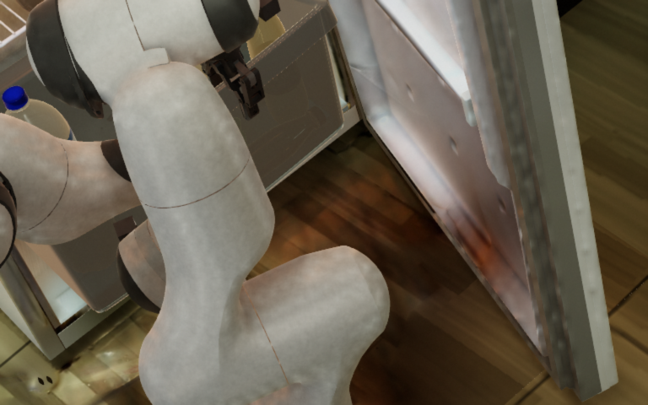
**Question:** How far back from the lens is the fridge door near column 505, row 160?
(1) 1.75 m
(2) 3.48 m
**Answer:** 1

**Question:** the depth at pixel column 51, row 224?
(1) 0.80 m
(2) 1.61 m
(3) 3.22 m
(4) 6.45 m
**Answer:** 2

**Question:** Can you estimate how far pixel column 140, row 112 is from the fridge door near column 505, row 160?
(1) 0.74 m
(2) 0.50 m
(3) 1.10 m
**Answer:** 2

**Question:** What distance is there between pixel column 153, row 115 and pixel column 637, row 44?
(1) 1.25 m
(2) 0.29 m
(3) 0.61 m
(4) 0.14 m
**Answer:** 1

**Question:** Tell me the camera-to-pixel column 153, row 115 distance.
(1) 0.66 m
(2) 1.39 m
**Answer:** 2

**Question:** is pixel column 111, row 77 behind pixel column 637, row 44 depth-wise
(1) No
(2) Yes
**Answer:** 1

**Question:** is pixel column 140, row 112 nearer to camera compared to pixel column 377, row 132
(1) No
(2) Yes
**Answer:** 2

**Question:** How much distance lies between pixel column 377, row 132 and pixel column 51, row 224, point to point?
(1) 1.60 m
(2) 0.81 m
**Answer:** 2

